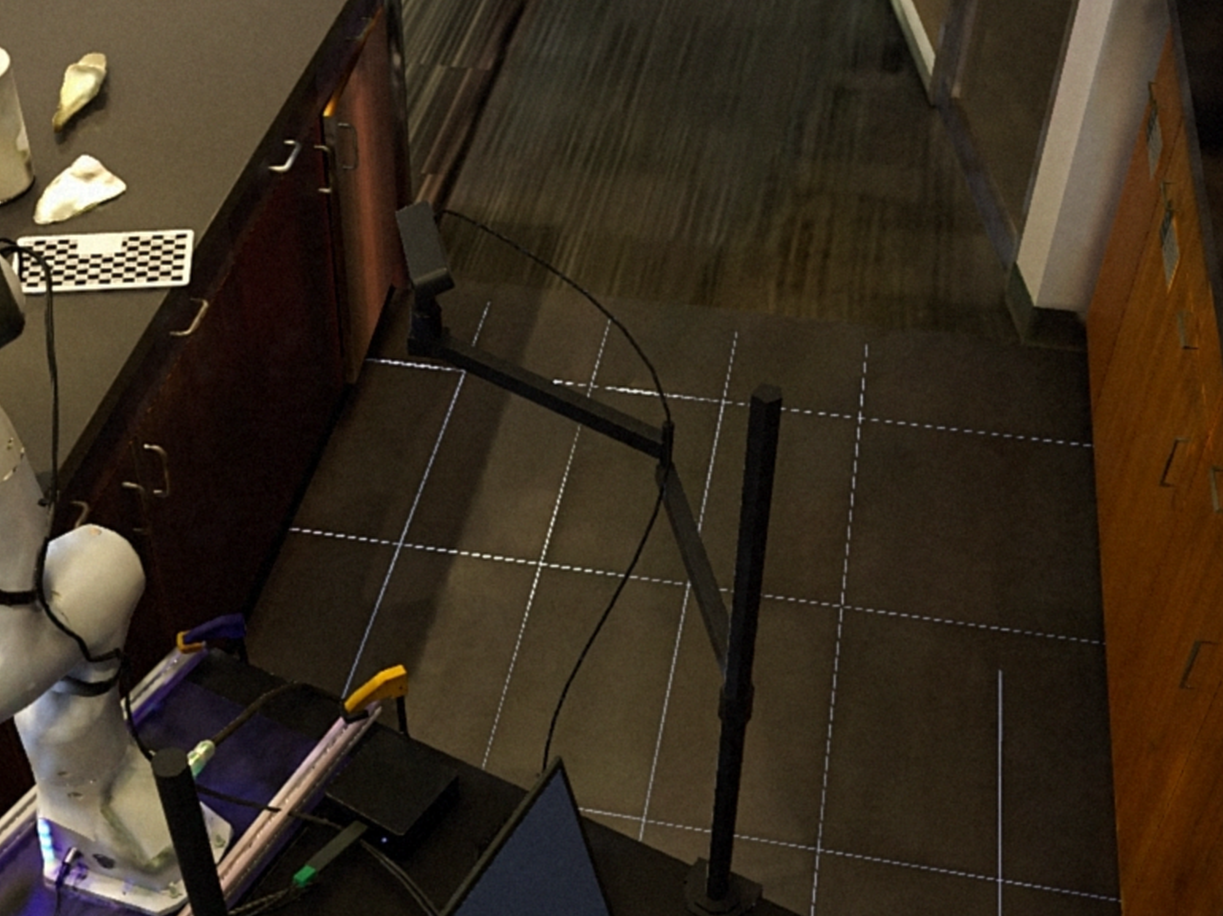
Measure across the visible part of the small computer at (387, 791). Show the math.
Real span ~ 12.6 cm
Endpoints: (345, 766), (439, 822)
Span in pixels = sqrt((439 - 345)**2 + (822 - 766)**2) = 109 px
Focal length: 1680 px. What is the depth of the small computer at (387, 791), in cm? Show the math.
Depth = focal length * real span / span in pixels = 1680 * 12.6 / 109 = 194.2 cm
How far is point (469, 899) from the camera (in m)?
1.46
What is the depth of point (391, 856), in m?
1.91
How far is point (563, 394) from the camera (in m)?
1.88
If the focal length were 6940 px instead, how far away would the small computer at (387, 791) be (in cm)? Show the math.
Depth = focal length * real span / span in pixels = 6940 * 12.6 / 109 = 802.2 cm
